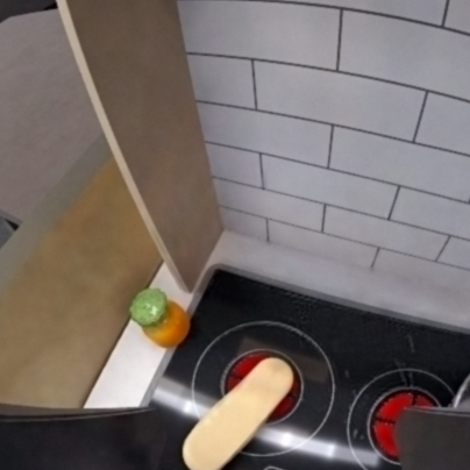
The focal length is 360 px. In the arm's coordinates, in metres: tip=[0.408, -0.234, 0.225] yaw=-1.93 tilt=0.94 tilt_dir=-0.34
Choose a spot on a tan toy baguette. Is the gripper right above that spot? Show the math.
Tan toy baguette: pixel (269, 391)
Where the gripper would land: (286, 445)
Offset right in the picture: about -0.011 m
Offset up in the picture: about 0.039 m
Picture right, in the arm's axes = (cos(yaw), sin(yaw)) = (cos(-1.93), sin(-1.93)) = (-0.352, -0.936)
Picture up, in the arm's axes = (-sin(yaw), cos(yaw)) = (0.936, -0.352)
Move = offset right * picture right + offset up * picture up = -0.011 * (-0.352, -0.936) + 0.039 * (0.936, -0.352) = (0.040, -0.003) m
Target = tip + move = (0.408, -0.234) + (0.040, -0.003) = (0.448, -0.237) m
Distance to move = sqrt(0.040^2 + (-0.003)^2) = 0.040 m
Lined up (within 0.02 m)? 0.040 >= 0.02, so no
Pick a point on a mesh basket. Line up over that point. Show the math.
Mesh basket: pixel (465, 393)
Where the gripper would land: (286, 445)
Offset right in the picture: about 0.140 m
Offset up in the picture: about 0.025 m
Picture right, in the arm's axes = (cos(yaw), sin(yaw)) = (cos(-1.93), sin(-1.93)) = (-0.352, -0.936)
Picture up, in the arm's axes = (-sin(yaw), cos(yaw)) = (0.936, -0.352)
Move = offset right * picture right + offset up * picture up = 0.140 * (-0.352, -0.936) + 0.025 * (0.936, -0.352) = (-0.026, -0.140) m
Target = tip + move = (0.408, -0.234) + (-0.026, -0.140) = (0.382, -0.374) m
Distance to move = sqrt((-0.026)^2 + (-0.140)^2) = 0.142 m
Lined up to begin with (within 0.02 m)? 0.142 >= 0.02, so no
